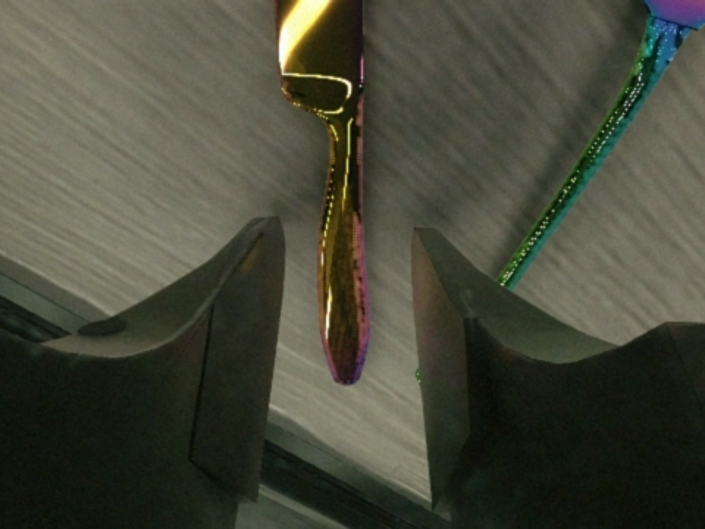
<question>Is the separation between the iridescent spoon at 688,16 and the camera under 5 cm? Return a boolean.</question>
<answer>false</answer>
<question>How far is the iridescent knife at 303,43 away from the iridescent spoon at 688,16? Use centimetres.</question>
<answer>about 7.7 cm</answer>
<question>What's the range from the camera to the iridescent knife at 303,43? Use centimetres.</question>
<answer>about 12.4 cm</answer>
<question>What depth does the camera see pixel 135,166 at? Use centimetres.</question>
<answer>about 14.9 cm</answer>
